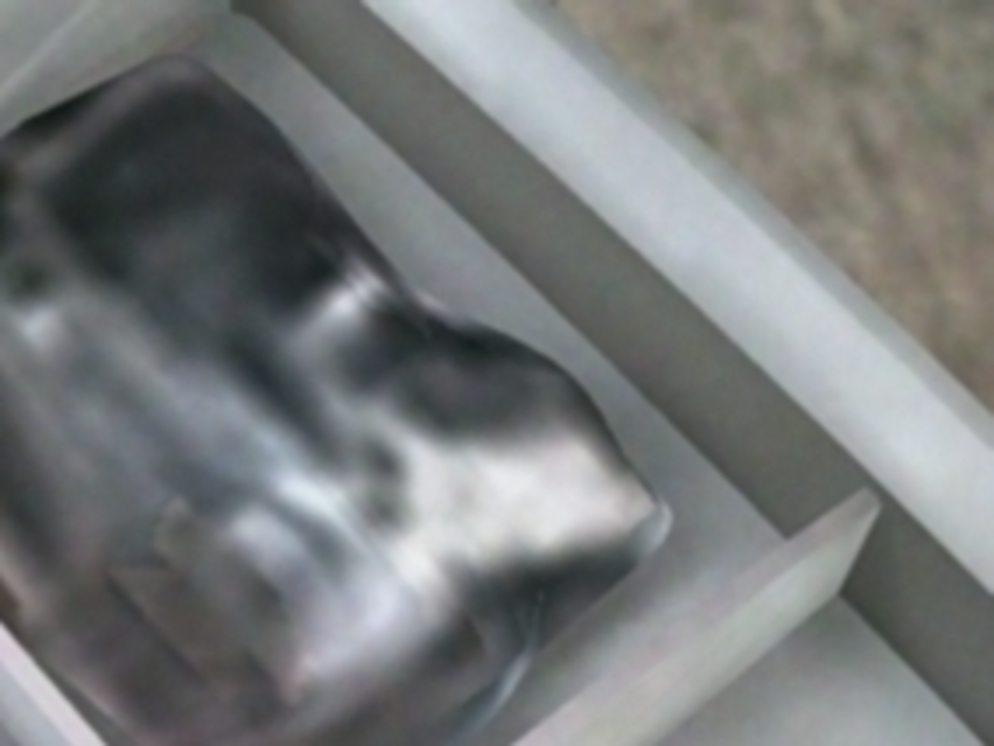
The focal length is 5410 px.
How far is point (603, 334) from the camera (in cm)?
35.4
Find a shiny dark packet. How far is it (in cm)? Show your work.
Pixel: (355, 460)
Edge pixels: (42, 660), (386, 259)
Span in pixels = sqrt((386 - 42)^2 + (660 - 259)^2) = 528 px
True span: about 3.5 cm
Depth = focal length * true span / span in pixels = 5410 * 3.5 / 528 = 35.9 cm
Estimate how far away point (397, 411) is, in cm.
34.6
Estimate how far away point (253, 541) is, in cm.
34.3
